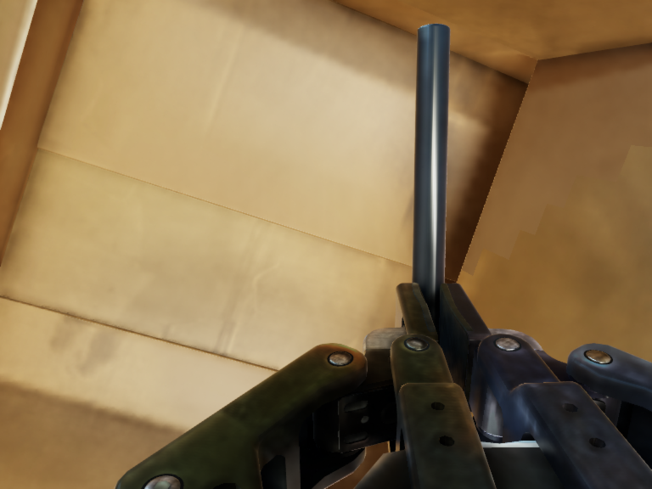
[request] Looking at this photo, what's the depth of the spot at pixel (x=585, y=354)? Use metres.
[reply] Somewhere near 0.119 metres.
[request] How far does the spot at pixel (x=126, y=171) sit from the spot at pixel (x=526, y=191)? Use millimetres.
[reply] The distance is about 277 millimetres.
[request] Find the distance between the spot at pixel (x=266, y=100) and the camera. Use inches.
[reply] I'd estimate 15.7 inches.
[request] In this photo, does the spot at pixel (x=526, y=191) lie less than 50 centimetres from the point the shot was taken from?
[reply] yes
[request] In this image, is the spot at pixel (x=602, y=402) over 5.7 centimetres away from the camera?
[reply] yes
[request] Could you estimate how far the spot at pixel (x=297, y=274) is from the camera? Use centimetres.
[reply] Its depth is about 42.7 centimetres.
